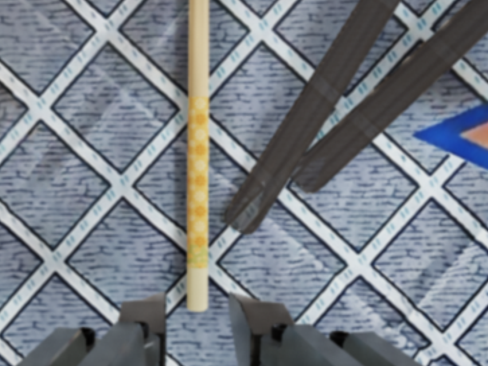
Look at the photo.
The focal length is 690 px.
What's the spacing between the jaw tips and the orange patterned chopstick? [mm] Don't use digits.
Thirty-five millimetres.

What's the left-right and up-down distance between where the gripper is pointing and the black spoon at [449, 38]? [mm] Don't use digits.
Right by ninety-two millimetres, then up by eighty-nine millimetres.

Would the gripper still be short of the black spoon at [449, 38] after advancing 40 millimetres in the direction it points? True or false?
False.

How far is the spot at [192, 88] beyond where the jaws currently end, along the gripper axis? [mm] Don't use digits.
Thirty-two millimetres.

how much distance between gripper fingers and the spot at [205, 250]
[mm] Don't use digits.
Thirty-four millimetres.

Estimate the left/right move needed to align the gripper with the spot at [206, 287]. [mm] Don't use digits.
Right by five millimetres.

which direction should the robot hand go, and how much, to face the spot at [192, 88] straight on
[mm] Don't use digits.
Left by one millimetre, then up by seventy-one millimetres.

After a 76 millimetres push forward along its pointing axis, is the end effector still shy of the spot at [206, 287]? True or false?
False.

